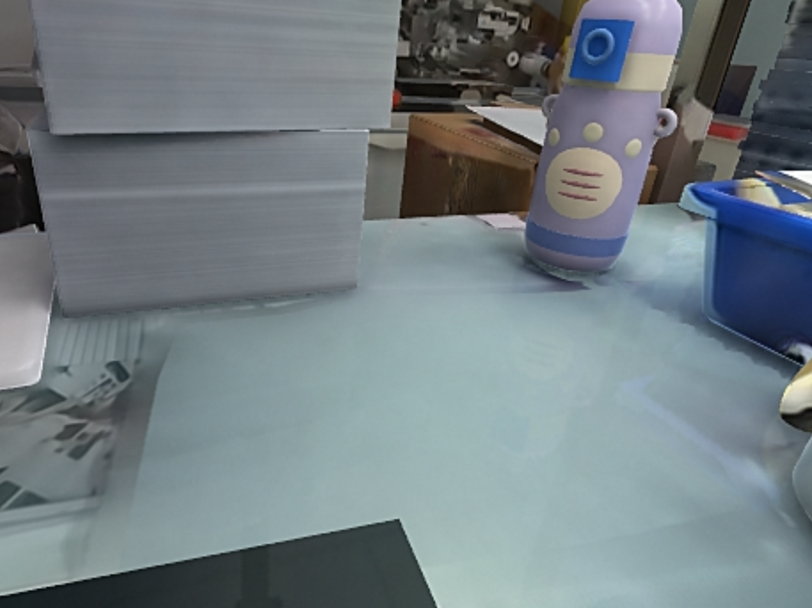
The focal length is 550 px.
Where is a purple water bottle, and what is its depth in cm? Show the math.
Position in the image: (581, 143)
Endpoints: (587, 271), (612, 90)
Span in pixels = sqrt((612 - 587)^2 + (271 - 90)^2) = 183 px
Real span ≈ 12.1 cm
Distance from the camera = focal length * real span / span in pixels = 550 * 12.1 / 183 = 36.4 cm
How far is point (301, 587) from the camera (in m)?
0.167
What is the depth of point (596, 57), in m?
0.342
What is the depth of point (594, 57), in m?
0.343
